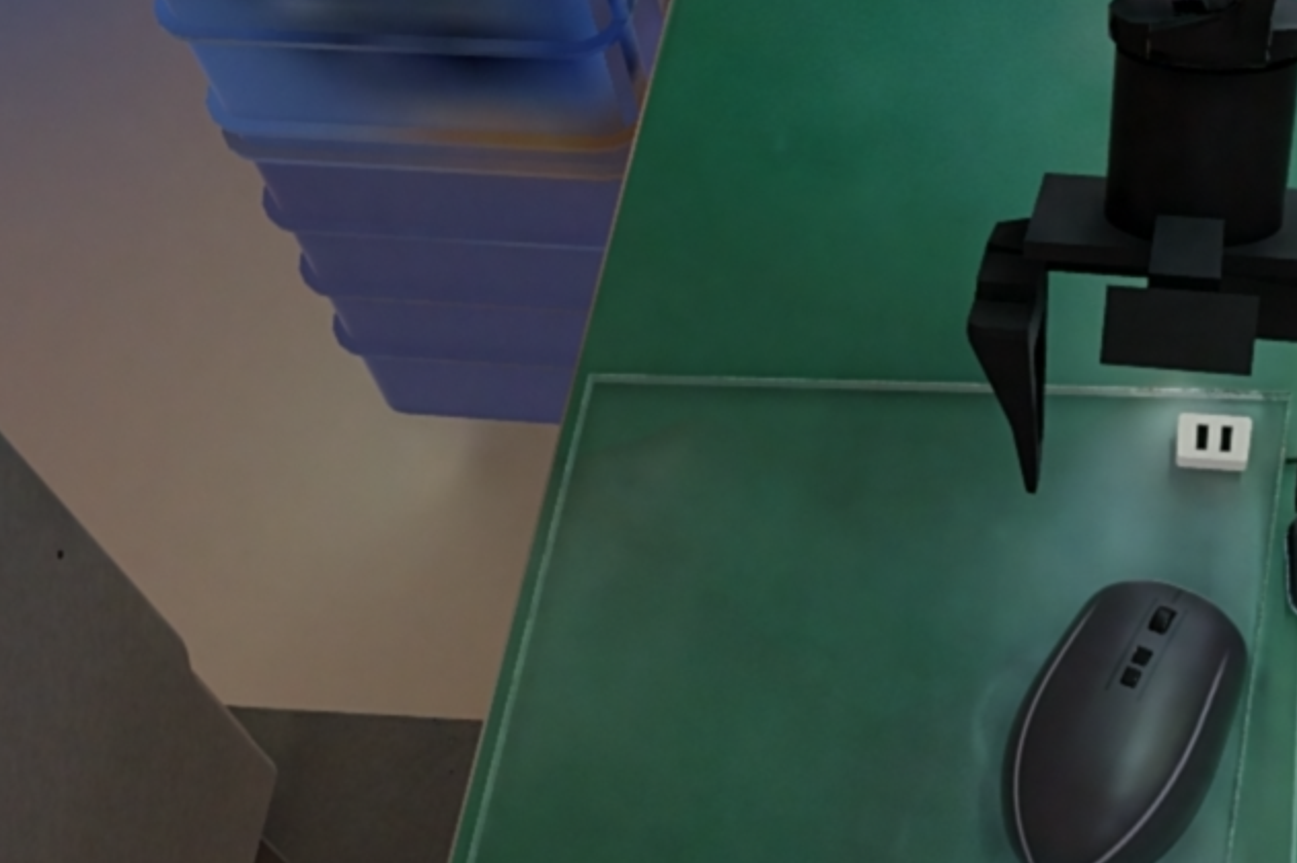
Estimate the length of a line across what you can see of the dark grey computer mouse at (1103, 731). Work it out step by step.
Actual size ≈ 7.4 cm
Edge pixels: (1025, 693), (1210, 785)
Apparent size = √((1210 − 1025)² + (785 − 693)²) = 207 px
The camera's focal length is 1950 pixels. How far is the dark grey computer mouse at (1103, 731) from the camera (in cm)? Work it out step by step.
Depth = focal length × actual size / apparent size = 1950 × 7.4 / 207 = 69.7 cm
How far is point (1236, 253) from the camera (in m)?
0.60
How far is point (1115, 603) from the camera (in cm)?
72.1
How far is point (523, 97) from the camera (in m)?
1.40
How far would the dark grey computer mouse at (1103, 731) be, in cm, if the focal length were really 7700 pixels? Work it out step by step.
Depth = focal length × actual size / apparent size = 7700 × 7.4 / 207 = 275.3 cm
